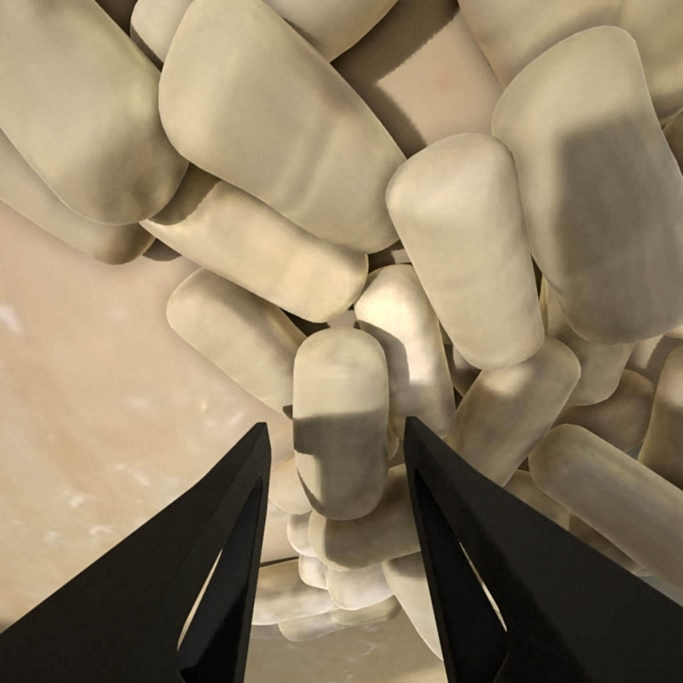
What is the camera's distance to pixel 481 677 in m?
0.073

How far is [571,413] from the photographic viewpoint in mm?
131

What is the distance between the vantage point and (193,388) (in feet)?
0.451

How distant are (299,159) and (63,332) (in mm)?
112

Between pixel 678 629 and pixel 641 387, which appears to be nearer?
pixel 678 629

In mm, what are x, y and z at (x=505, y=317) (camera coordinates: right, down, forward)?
(39, -6, 85)

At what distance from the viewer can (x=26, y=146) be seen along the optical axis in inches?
2.43

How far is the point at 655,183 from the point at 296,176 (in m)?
0.063

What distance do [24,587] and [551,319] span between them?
1.019 feet

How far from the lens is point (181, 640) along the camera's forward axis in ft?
0.825

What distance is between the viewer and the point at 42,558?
7.64 inches

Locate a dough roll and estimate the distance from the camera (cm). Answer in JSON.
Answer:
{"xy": [327, 471], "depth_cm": 10.1}

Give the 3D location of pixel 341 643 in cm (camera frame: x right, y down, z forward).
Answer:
(0.0, 22.4, 26.2)

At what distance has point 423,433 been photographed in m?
0.093

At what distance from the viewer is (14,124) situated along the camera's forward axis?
0.199 ft

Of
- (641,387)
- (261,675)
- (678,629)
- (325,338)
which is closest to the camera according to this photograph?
(678,629)

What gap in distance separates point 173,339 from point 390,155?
95 millimetres

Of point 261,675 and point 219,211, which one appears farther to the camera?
point 261,675
